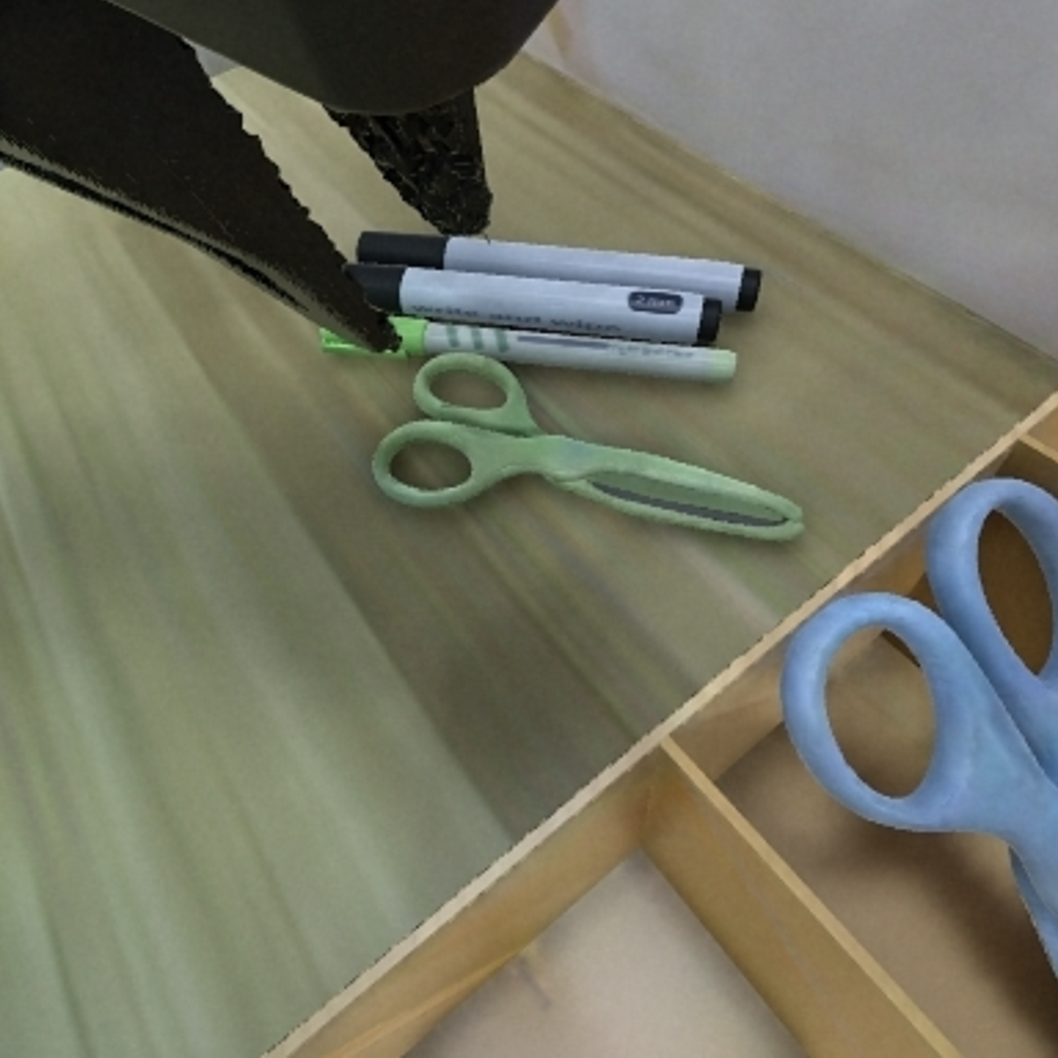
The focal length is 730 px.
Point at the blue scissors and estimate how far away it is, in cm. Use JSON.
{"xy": [1007, 712], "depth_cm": 11.5}
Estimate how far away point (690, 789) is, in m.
0.104
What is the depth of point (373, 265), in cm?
26.7
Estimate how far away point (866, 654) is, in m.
0.183
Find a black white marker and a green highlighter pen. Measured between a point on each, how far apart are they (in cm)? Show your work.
Black white marker: pixel (657, 312), depth: about 23.9 cm
Green highlighter pen: pixel (637, 359), depth: about 23.7 cm
Offset across the image: about 1.7 cm
Depth offset = 23.9 - 23.7 = 0.2 cm
Total distance = sqrt(offset across the image^2 + depth offset^2) = sqrt(1.7^2 + 0.2^2) = 1.7 cm
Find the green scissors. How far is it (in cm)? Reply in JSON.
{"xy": [761, 513], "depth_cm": 20.4}
